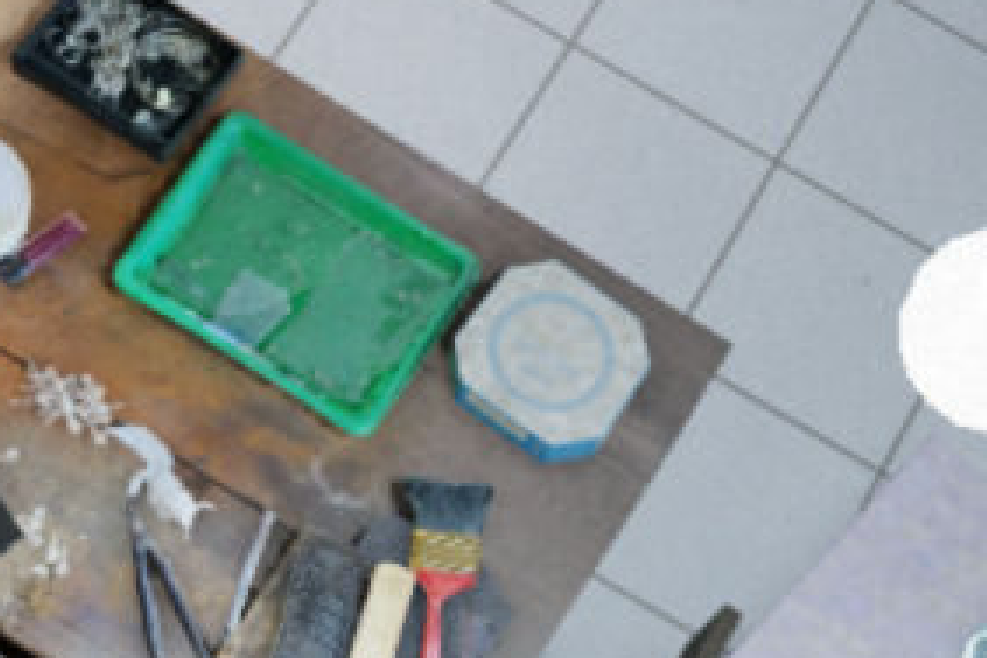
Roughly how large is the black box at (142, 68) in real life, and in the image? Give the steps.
True size ≈ 15.1 cm
Edges: (50, 7), (205, 110)
Size in the image = √((205 - 50)² + (110 - 7)²) = 186 px
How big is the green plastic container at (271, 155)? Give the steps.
True size ≈ 23.7 cm
Edges: (169, 192), (426, 355)
Size in the image = √((426 - 169)² + (355 - 192)²) = 304 px
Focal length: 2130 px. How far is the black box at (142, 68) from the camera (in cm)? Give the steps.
Depth = focal length · true size / size in the image = 2130 · 15.1 / 186 = 172.9 cm
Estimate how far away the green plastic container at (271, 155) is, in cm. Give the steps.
Depth = focal length · true size / size in the image = 2130 · 23.7 / 304 = 166.1 cm
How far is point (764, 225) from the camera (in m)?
2.674
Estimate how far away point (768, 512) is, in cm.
256.9
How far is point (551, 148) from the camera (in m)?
2.659
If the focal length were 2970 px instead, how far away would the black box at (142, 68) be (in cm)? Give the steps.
Depth = focal length · true size / size in the image = 2970 · 15.1 / 186 = 241.1 cm
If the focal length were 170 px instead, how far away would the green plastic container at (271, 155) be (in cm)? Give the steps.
Depth = focal length · true size / size in the image = 170 · 23.7 / 304 = 13.3 cm
